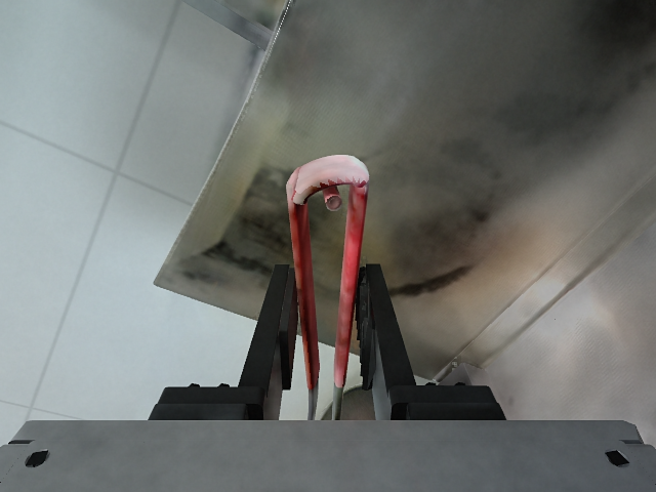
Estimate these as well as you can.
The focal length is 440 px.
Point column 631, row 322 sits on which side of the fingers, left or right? right
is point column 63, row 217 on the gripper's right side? no
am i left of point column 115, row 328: no
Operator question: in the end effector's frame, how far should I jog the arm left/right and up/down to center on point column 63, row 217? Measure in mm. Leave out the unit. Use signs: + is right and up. (-263, -57)
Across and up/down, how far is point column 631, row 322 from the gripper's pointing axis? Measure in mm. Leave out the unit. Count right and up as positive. (282, -134)
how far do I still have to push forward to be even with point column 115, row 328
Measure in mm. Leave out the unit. 266
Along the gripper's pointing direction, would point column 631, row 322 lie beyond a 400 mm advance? no
